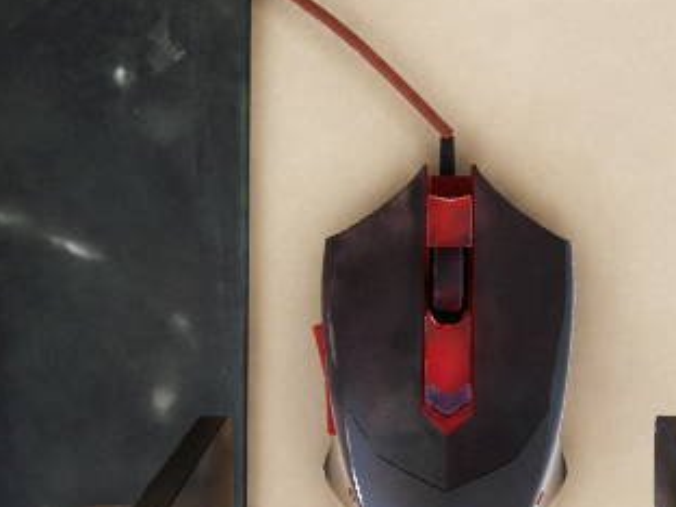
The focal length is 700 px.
* **more distant of the spot at <408, 408> / the spot at <326, 469>:** The spot at <326, 469>.
* **straight-line distance the spot at <180, 423> to the spot at <252, 440>:** 22 millimetres.
* **depth of the spot at <625, 501>:** 214 millimetres.
* **the spot at <180, 423> distance from viewpoint:** 224 millimetres.
* **straight-line distance the spot at <635, 278> to the spot at <445, 193>:** 64 millimetres.
